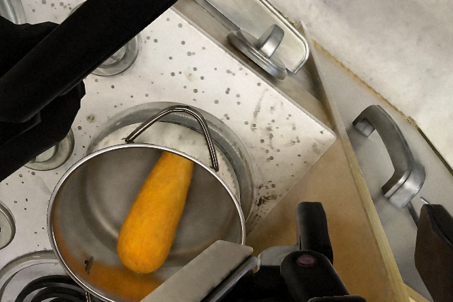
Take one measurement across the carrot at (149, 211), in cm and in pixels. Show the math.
Physical size ≈ 3.6 cm
Edge pixels: (131, 204), (178, 222)
Size in the image = sqrt((178 - 131)^2 + (222 - 204)^2) = 50 px
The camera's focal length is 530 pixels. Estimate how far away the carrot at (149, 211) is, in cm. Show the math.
Distance = focal length * physical size / size in the image = 530 * 3.6 / 50 = 38.2 cm
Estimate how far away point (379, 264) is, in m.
0.249
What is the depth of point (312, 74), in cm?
59.4
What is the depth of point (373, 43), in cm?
93.6
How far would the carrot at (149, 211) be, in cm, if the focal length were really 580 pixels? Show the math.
Distance = focal length * physical size / size in the image = 580 * 3.6 / 50 = 41.8 cm
